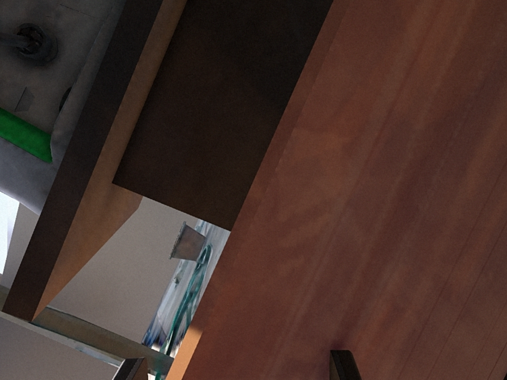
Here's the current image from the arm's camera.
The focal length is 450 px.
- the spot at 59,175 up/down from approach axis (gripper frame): 6.6 centimetres up
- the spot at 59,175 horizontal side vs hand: left
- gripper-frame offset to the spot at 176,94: 3.4 centimetres left, 10.2 centimetres up, 7.5 centimetres forward
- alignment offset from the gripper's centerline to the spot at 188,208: 3.0 centimetres left, 4.6 centimetres up
